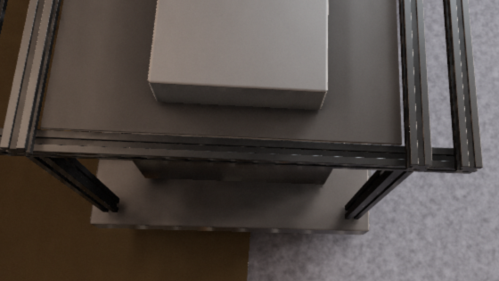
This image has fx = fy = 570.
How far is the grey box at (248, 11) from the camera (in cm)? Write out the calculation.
Actual size ≈ 22.9 cm
Opposite edges: (156, 7), (327, 16)
Size in the image = √((327 - 156)² + (16 - 7)²) = 171 px
Depth = focal length · actual size / size in the image = 570 · 22.9 / 171 = 76.3 cm
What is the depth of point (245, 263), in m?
1.41
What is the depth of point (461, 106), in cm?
81.1
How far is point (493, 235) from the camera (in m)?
1.51
